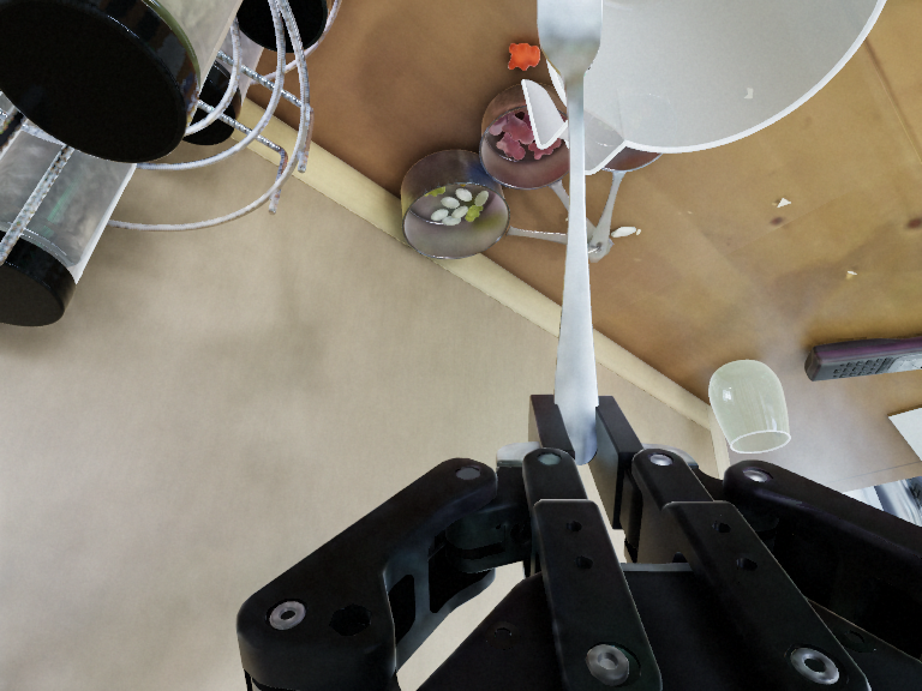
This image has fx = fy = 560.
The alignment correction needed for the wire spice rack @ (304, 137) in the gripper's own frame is 9.6 centimetres left and 8.6 centimetres up.
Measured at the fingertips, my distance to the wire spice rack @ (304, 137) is 15.1 centimetres.
